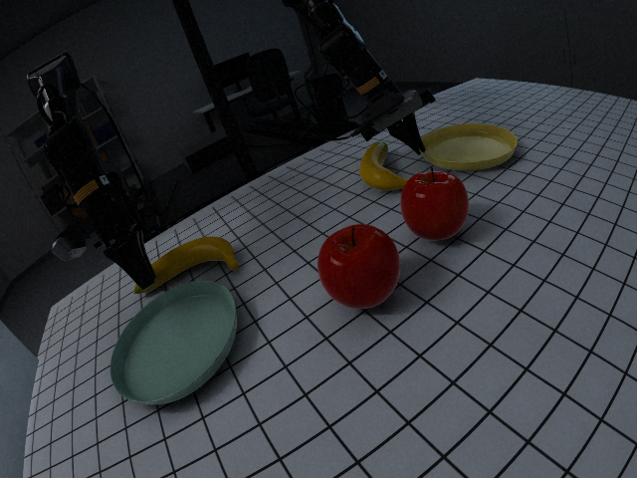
- What is the Euclidean distance between the yellow plate at [442, 143] and the light green plate at [171, 369] (mm)?
- roughly 583 millimetres
- Is it the light green plate at [171, 369] or the surface at [328, 365] that's farther from the camera?
- the light green plate at [171, 369]
- Which of these is closer to the viewer: the yellow plate at [442, 143] or the surface at [629, 301]?
- the surface at [629, 301]
- I need to know which of the surface at [454, 141] and the surface at [358, 360] is farther from the camera.
- the surface at [454, 141]
- Tell me the distance from the viewpoint to the surface at [552, 475]. [mm]
- roughly 133 millimetres
- Quick one: the surface at [386, 410] nearer the lens than the surface at [208, 377]? True or false?
- true
- Kindly provide the distance between the surface at [358, 360] and the surface at [454, 141]. [mm]
- roughly 477 millimetres
